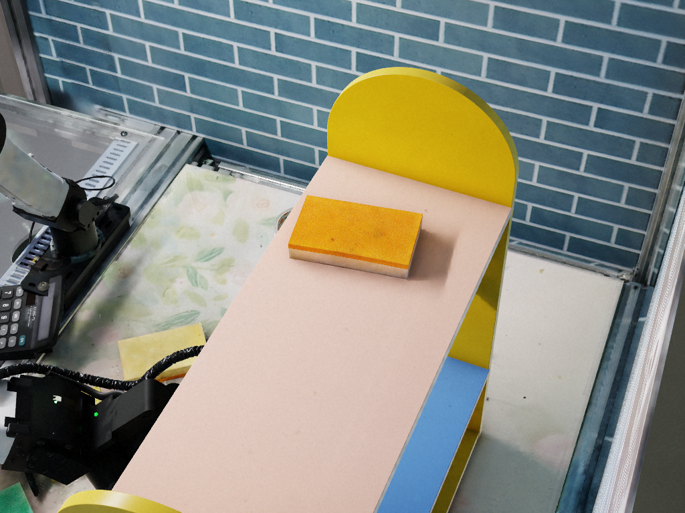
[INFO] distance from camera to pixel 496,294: 1.18 m
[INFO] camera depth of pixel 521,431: 1.39 m
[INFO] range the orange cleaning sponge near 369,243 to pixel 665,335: 0.67 m
